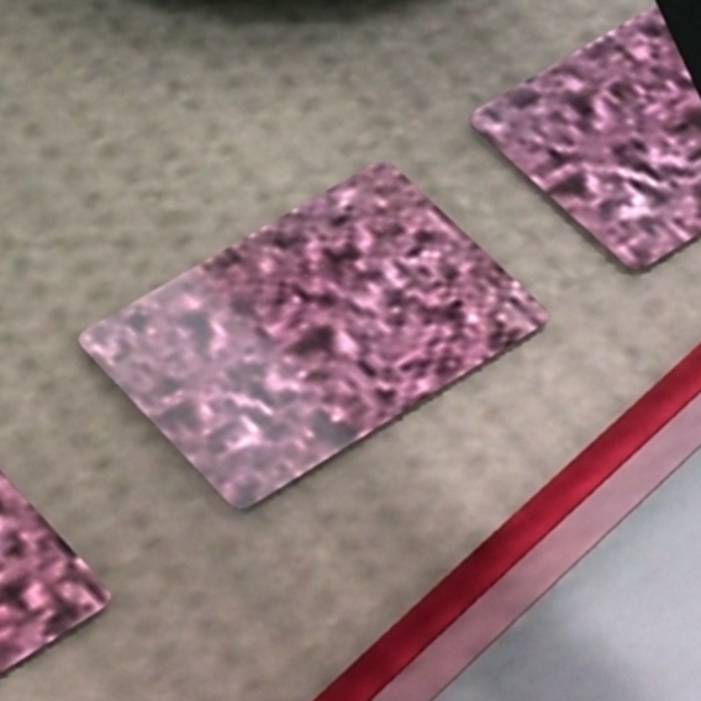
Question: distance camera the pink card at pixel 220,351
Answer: 663 mm

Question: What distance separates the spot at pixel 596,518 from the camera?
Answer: 638 mm

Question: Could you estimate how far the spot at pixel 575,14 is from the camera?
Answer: 733 mm

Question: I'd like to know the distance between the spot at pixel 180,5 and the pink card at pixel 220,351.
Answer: 106 mm

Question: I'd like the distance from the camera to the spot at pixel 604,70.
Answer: 719 mm

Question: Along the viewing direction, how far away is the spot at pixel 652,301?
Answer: 679 mm

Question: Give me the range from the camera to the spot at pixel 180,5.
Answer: 730 mm

